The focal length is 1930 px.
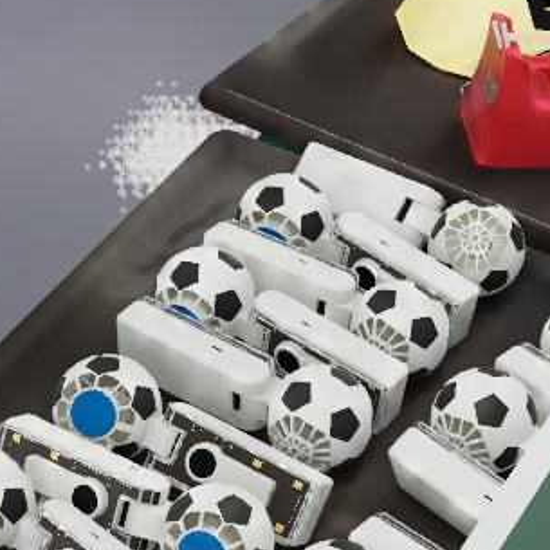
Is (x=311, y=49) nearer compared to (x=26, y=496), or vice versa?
(x=26, y=496)

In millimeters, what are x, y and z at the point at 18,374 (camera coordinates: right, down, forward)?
(-159, 62, 1206)

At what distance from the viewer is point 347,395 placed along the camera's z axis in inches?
44.45

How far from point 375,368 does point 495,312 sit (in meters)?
0.143

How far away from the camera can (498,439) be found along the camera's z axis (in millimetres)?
1130

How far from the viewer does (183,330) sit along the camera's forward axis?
46.53 inches

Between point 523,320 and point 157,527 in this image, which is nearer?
point 157,527

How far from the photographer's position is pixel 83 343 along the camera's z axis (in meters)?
1.232

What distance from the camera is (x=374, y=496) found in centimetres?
114.8

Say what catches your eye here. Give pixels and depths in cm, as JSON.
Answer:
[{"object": "red tape dispenser", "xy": [520, 87], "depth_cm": 136.3}]

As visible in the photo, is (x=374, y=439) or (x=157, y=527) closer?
(x=157, y=527)

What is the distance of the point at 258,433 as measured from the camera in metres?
1.182

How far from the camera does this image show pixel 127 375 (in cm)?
112.6

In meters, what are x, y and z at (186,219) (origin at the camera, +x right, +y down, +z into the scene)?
(-0.061, -0.038, 1.332)

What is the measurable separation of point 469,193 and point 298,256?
0.181 meters

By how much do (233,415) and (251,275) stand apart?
11.3cm

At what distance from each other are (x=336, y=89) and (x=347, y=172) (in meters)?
0.165

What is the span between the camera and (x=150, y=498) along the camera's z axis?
1.072 meters
